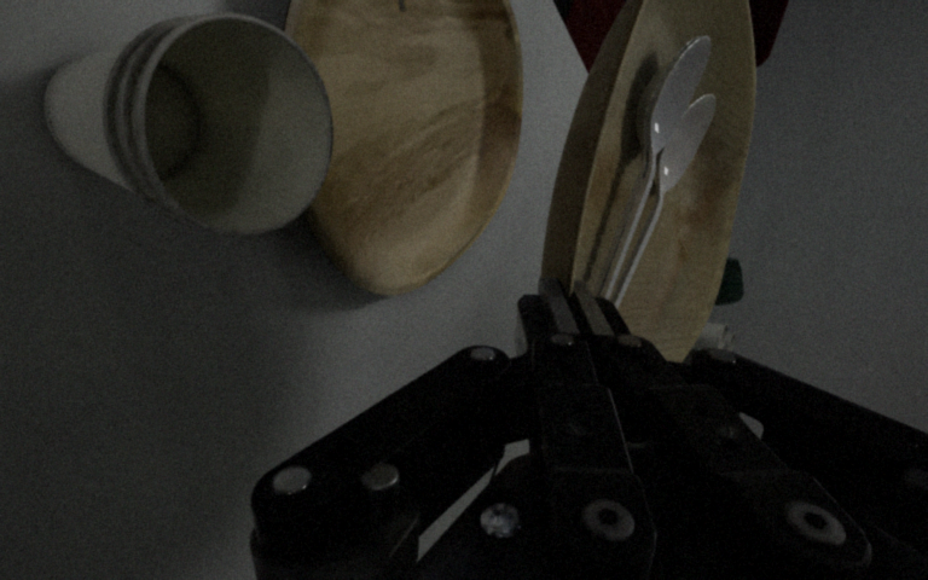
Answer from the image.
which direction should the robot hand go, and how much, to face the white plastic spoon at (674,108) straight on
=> 2.8 inches to the right and 1.8 inches up
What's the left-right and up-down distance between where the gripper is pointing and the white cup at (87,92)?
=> 6.5 inches to the left and 2.2 inches up
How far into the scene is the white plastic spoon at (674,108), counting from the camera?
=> 10.1 inches
